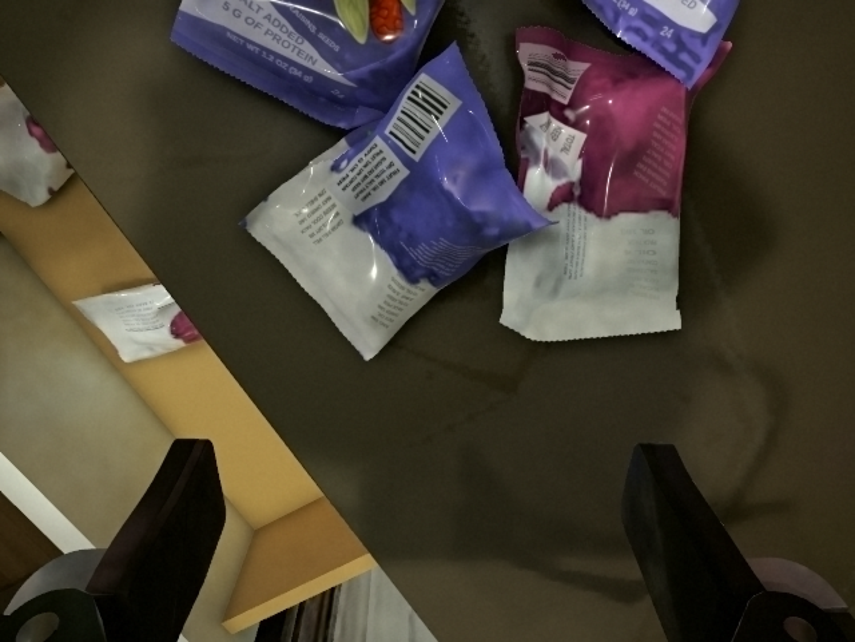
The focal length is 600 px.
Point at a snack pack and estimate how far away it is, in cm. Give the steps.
Position in the image: (398, 252)
Endpoints: (347, 133), (462, 275)
Size in pixels = √((462 − 347)² + (275 − 133)²) = 183 px
Real size ≈ 6.7 cm
Distance from the camera = focal length × real size ÷ size in pixels = 600 × 6.7 ÷ 183 = 22.0 cm
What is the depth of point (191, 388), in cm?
45.1
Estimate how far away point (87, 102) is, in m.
0.220
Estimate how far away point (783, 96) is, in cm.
22.6
